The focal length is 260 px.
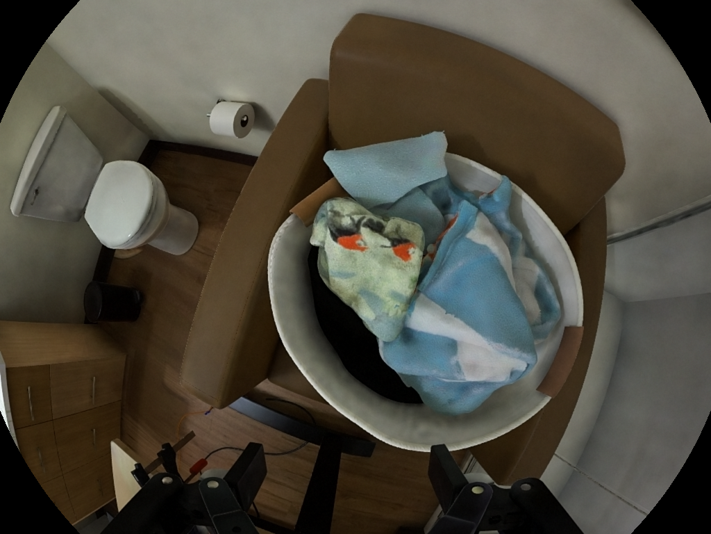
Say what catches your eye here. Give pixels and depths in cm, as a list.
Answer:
- white toilet paper roll (229, 116): 65.0 cm
- black pedal bin (119, 297): 95.2 cm
- pale green cloth (389, 270): 30.0 cm

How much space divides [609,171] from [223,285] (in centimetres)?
70.3

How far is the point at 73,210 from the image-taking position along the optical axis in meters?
0.717

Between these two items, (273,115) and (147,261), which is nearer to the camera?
(273,115)

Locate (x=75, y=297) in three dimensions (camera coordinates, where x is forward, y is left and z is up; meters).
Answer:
(0.900, 1.622, -0.175)

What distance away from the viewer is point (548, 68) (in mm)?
285

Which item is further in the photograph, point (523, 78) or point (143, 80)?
point (143, 80)

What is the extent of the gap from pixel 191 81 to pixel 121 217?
1.814 ft

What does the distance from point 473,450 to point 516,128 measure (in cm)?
69.8

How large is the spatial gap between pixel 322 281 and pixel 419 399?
0.272m

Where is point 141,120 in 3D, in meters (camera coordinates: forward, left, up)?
(0.922, 1.139, 0.777)

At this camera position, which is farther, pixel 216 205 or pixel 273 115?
pixel 216 205

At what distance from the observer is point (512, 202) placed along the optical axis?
35.5 centimetres

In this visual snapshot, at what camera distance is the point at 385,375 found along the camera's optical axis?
0.445 metres

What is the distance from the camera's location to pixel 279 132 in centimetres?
44.3

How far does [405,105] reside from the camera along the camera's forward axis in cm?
35.7

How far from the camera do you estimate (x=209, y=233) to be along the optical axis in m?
1.157

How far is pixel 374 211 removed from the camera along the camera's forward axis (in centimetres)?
35.3
